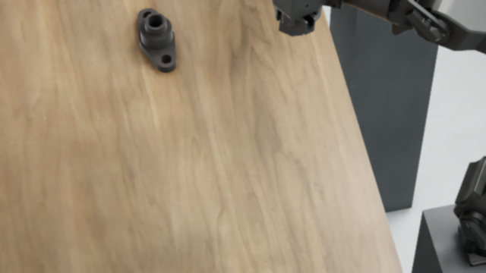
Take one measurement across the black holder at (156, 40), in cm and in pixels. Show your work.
Actual size ≈ 4.8 cm
Edges: (139, 42), (174, 38)
Size in pixels = √((174 − 139)² + (42 − 38)²) = 35 px
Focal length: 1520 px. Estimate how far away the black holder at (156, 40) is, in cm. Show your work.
Depth = focal length × actual size ÷ size in pixels = 1520 × 4.8 ÷ 35 = 208.5 cm
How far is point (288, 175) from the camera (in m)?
2.012
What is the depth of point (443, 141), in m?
2.928
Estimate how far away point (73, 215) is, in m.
1.982
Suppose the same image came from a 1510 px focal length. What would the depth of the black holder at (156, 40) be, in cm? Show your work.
Depth = focal length × actual size ÷ size in pixels = 1510 × 4.8 ÷ 35 = 207.1 cm
